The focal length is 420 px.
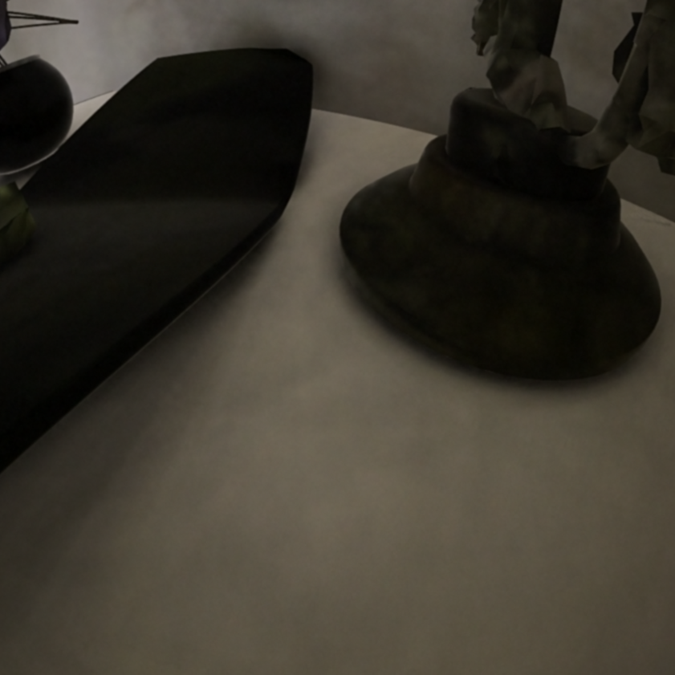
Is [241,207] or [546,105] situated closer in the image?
[546,105]

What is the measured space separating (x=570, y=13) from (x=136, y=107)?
7.73 inches

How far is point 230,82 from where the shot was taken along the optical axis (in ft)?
0.558

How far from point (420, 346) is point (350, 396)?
18 millimetres

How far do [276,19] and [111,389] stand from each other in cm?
21.0

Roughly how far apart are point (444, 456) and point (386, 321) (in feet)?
0.104

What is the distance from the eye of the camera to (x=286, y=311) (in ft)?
0.283

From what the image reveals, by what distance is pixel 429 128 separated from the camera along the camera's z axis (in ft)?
0.564

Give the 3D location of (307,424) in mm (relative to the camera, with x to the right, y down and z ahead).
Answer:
(-5, 14, 67)

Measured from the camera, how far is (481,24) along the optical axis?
0.090m

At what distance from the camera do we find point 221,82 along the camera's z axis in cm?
17.1

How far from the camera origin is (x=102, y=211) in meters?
0.114

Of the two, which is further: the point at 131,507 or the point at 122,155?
the point at 122,155

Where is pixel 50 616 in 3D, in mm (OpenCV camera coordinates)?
(-41, 41, 41)

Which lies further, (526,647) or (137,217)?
(137,217)

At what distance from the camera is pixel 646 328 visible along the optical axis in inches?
2.77

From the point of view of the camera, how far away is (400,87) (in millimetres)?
167
